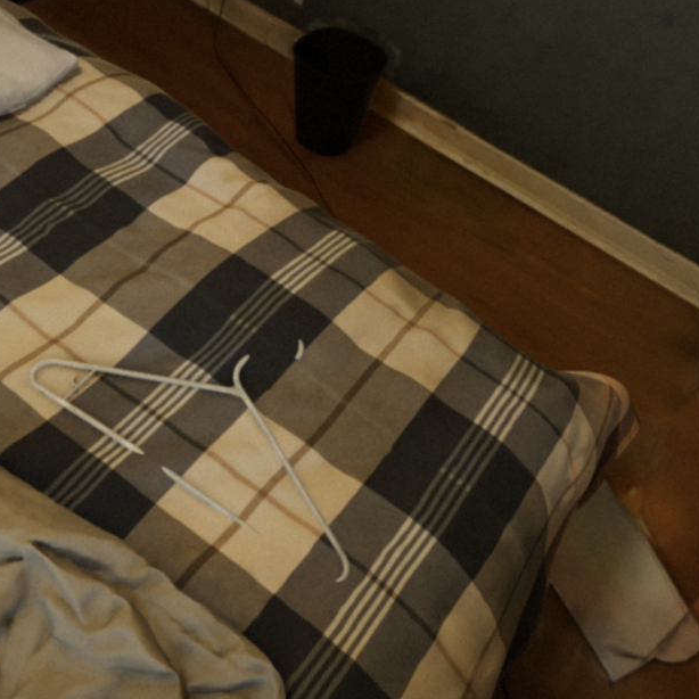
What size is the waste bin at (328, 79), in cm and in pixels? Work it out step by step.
Real span ≈ 33.6 cm
Edge pixels: (302, 145), (350, 30)
Span in pixels = sqrt((350 - 302)^2 + (145 - 30)^2) = 125 px
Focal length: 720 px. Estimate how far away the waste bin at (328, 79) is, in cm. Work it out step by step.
Depth = focal length * real span / span in pixels = 720 * 33.6 / 125 = 193.5 cm
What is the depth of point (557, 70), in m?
1.85
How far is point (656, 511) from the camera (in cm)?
155.9
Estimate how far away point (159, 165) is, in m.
1.06
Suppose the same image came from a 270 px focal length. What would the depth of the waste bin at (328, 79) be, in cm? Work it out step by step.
Depth = focal length * real span / span in pixels = 270 * 33.6 / 125 = 72.6 cm
